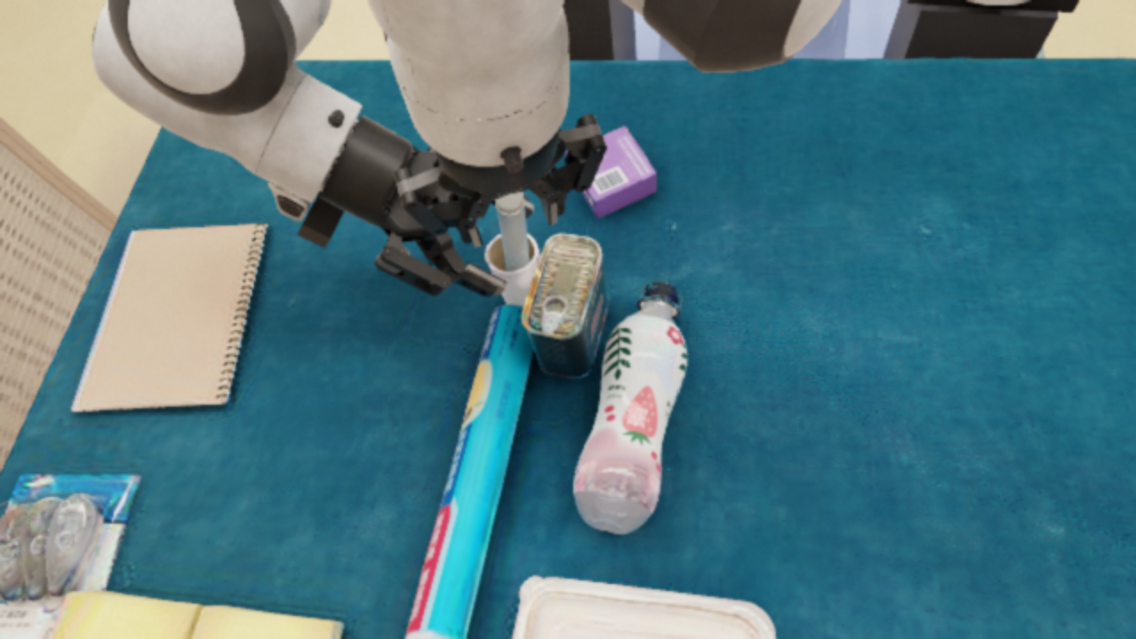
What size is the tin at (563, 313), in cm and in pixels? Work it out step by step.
Actual span ≈ 13.0 cm
Endpoints: (549, 374), (583, 236)
Span in pixels = sqrt((583 - 549)^2 + (374 - 236)^2) = 142 px
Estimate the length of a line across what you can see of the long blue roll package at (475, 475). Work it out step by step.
Actual span ≈ 4.5 cm
Endpoints: (451, 469), (503, 482)
Span in pixels = sqrt((503 - 451)^2 + (482 - 469)^2) = 54 px
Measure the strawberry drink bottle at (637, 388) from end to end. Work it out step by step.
Actual span ≈ 20.0 cm
Endpoints: (606, 530), (657, 300)
Span in pixels = sqrt((657 - 606)^2 + (530 - 300)^2) = 236 px
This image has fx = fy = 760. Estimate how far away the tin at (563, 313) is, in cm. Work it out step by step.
Depth = focal length * actual span / span in pixels = 760 * 13.0 / 142 = 69.6 cm
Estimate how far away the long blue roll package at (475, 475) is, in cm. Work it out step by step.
Depth = focal length * actual span / span in pixels = 760 * 4.5 / 54 = 63.3 cm
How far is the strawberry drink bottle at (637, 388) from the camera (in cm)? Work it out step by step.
Depth = focal length * actual span / span in pixels = 760 * 20.0 / 236 = 64.4 cm
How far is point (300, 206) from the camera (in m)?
0.631
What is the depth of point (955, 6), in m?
0.854
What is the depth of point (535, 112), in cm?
37.2
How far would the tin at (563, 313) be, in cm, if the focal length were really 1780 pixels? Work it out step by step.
Depth = focal length * actual span / span in pixels = 1780 * 13.0 / 142 = 163.0 cm
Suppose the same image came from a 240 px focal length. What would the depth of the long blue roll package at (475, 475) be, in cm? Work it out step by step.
Depth = focal length * actual span / span in pixels = 240 * 4.5 / 54 = 20.0 cm
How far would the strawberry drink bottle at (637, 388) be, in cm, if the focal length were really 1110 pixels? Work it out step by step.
Depth = focal length * actual span / span in pixels = 1110 * 20.0 / 236 = 94.1 cm
